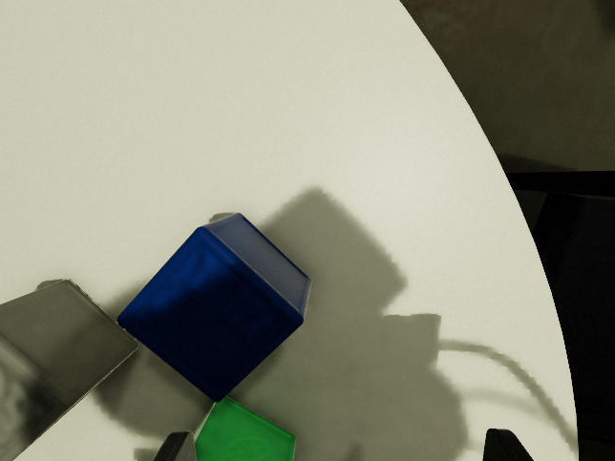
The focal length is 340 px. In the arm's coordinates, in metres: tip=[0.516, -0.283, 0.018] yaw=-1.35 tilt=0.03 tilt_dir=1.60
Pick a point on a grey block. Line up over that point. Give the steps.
Grey block: pixel (42, 348)
Spot straight below the gripper: (336, 328)
Error right in the picture ≈ -0.127 m
Error up in the picture ≈ 0.009 m, after correcting for the viewing angle (in raw pixels, the point is below the landing spot)
Picture right, in the arm's axes = (cos(yaw), sin(yaw)) = (cos(-1.35), sin(-1.35)) = (0.219, -0.976)
Picture up, in the arm's axes = (-sin(yaw), cos(yaw)) = (0.976, 0.219)
Move = error right × picture right + error up × picture up = -0.127 × (0.219, -0.976) + 0.009 × (0.976, 0.219) = (-0.019, 0.126) m
New position = tip + move = (0.516, -0.283) + (-0.019, 0.126) = (0.497, -0.157) m
Length of the move = √((-0.019)² + 0.126²) = 0.127 m
Lined up to begin with (within 0.02 m)? 0.127 ≥ 0.02, so no
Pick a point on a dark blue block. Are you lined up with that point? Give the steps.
Dark blue block: pixel (207, 281)
Spot straight below the gripper: (336, 328)
Error right in the picture ≈ -0.049 m
Error up in the picture ≈ 0.044 m
Picture right, in the arm's axes = (cos(yaw), sin(yaw)) = (cos(-1.35), sin(-1.35)) = (0.219, -0.976)
Picture up, in the arm's axes = (-sin(yaw), cos(yaw)) = (0.976, 0.219)
Move = error right × picture right + error up × picture up = -0.049 × (0.219, -0.976) + 0.044 × (0.976, 0.219) = (0.032, 0.057) m
New position = tip + move = (0.516, -0.283) + (0.032, 0.057) = (0.548, -0.226) m
Length of the move = √(0.032² + 0.057²) = 0.065 m
Lined up (within 0.02 m)? 0.065 ≥ 0.02, so no
